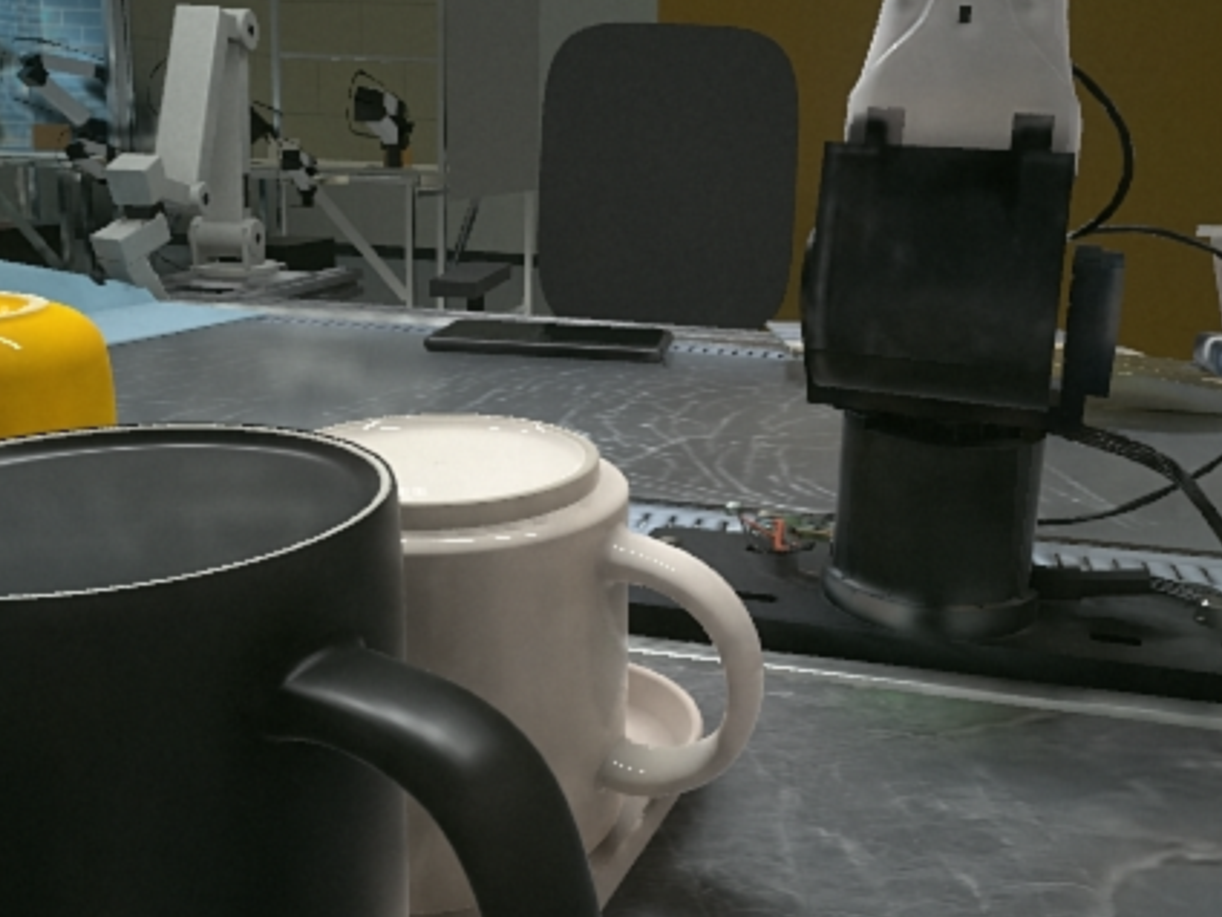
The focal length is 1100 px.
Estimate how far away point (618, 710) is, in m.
0.241
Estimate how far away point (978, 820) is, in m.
0.260
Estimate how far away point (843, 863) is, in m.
0.243
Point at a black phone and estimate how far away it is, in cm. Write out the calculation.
Location: (586, 338)
Edge pixels: (432, 334), (668, 346)
Size in the image = √((668 - 432)² + (346 - 334)²) = 236 px
True size ≈ 16.2 cm
Distance = focal length × true size / size in the image = 1100 × 16.2 / 236 = 75.5 cm
